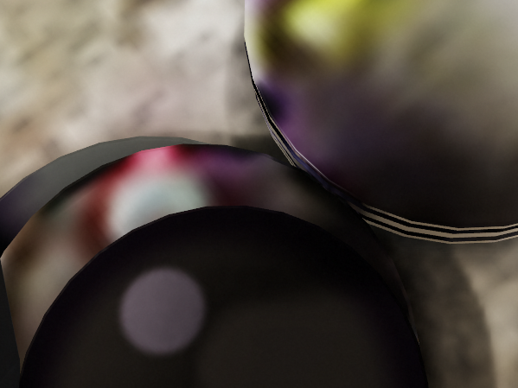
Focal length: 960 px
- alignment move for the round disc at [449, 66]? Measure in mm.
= right by 15; up by 12
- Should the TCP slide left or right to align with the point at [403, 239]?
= right
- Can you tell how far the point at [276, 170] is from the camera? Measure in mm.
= 86
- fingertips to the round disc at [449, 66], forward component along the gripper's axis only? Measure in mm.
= 18
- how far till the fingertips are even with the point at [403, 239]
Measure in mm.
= 15
